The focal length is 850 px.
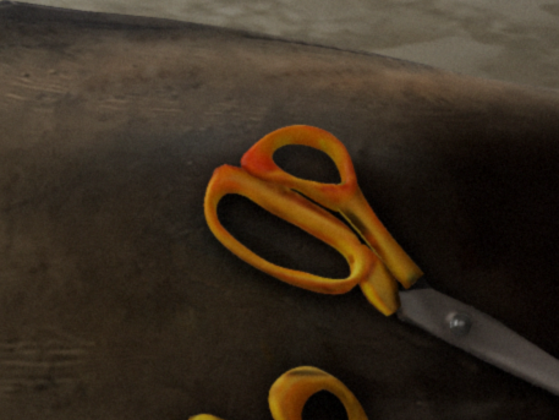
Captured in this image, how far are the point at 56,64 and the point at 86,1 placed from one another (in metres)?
0.572

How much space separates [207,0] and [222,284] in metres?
0.659

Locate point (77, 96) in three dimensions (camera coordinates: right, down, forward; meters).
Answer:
(-0.102, -0.057, 0.442)

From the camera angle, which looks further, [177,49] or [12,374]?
[177,49]

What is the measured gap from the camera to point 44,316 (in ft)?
1.306

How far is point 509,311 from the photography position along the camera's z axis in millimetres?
401

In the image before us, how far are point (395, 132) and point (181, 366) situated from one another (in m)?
0.162

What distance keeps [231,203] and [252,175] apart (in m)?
0.019

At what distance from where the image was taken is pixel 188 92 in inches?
17.81

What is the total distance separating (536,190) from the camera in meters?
0.422

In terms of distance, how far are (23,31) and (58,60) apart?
2.8 centimetres

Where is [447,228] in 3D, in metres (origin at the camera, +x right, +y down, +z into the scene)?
(0.083, 0.009, 0.415)

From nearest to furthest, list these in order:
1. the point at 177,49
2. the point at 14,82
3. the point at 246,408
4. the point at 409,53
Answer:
the point at 246,408
the point at 14,82
the point at 177,49
the point at 409,53

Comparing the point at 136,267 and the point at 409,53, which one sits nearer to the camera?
the point at 136,267

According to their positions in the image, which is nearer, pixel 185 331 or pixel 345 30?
pixel 185 331

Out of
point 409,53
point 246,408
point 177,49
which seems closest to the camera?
point 246,408

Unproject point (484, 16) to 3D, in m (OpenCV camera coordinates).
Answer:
(0.243, -0.229, 1.000)

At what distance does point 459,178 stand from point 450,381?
10.3cm

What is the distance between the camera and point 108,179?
421mm

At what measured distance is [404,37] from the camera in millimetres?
989

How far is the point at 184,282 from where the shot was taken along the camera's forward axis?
404 millimetres

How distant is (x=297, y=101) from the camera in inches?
17.90

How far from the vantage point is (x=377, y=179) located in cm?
42.3
